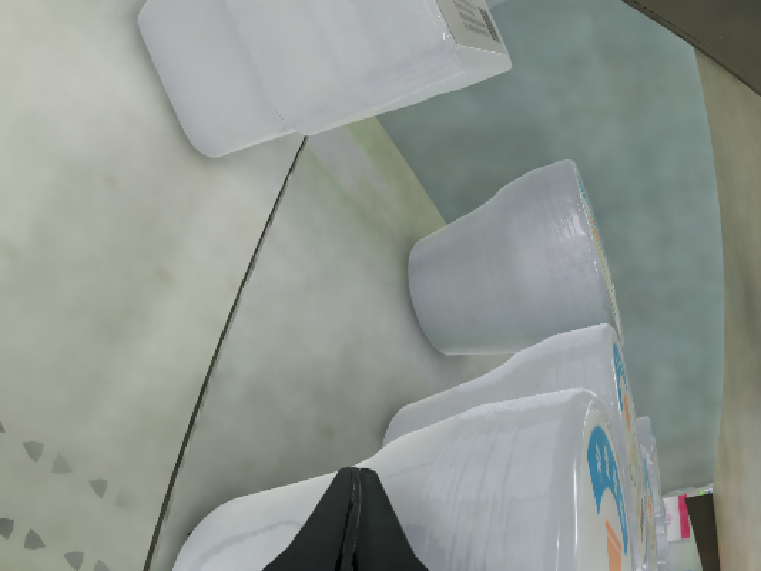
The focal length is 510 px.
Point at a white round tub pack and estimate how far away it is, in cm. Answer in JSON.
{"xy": [546, 249], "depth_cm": 29.5}
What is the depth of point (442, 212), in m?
0.491
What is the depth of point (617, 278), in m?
0.523
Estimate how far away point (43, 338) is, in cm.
13.5
